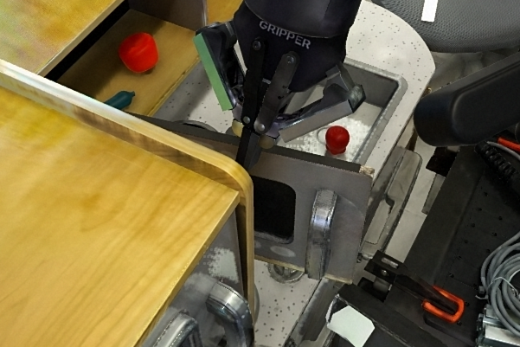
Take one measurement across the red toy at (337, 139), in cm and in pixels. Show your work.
Physical span ≈ 5.0 cm
Endpoints: (337, 125), (337, 154)
Span in pixels = 154 − 125 = 29 px
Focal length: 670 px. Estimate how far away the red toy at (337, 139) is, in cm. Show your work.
Distance = focal length × physical span / span in pixels = 670 × 5.0 / 29 = 115.5 cm
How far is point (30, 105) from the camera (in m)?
0.54
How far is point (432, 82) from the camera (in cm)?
171.1
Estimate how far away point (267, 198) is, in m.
0.60
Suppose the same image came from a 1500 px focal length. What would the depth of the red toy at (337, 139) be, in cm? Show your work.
Distance = focal length × physical span / span in pixels = 1500 × 5.0 / 29 = 258.6 cm
